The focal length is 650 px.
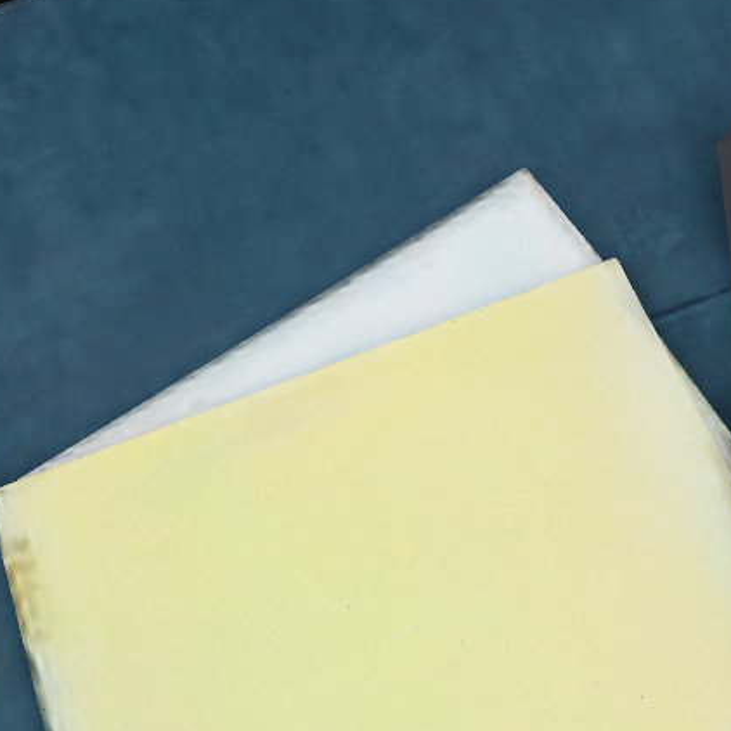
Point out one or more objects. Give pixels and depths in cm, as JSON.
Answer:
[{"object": "pale yellow notebook", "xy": [560, 534], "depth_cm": 27.6}, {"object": "white paper", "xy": [316, 335], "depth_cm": 29.7}]

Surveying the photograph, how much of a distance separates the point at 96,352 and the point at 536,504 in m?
0.208

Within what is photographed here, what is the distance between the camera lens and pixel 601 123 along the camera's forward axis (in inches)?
12.32

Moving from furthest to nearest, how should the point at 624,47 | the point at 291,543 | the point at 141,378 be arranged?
the point at 624,47, the point at 141,378, the point at 291,543

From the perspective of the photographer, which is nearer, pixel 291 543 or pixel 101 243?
pixel 291 543

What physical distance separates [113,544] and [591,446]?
206 millimetres

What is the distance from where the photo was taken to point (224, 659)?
0.271 m

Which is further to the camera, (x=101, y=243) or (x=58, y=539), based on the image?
(x=101, y=243)

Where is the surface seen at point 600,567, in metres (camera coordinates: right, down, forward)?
(0.093, 0.080, 0.273)

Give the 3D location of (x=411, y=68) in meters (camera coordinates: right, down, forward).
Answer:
(0.023, -0.151, 0.320)

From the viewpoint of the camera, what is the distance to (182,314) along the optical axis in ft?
0.994

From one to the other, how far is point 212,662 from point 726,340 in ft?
0.847

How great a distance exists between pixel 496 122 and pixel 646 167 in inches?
2.90

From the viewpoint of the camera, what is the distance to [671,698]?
0.265 m

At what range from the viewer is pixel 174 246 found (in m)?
0.309

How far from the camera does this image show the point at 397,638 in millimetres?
271

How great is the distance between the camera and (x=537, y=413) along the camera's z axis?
28.3cm

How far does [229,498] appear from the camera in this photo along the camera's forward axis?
0.281m
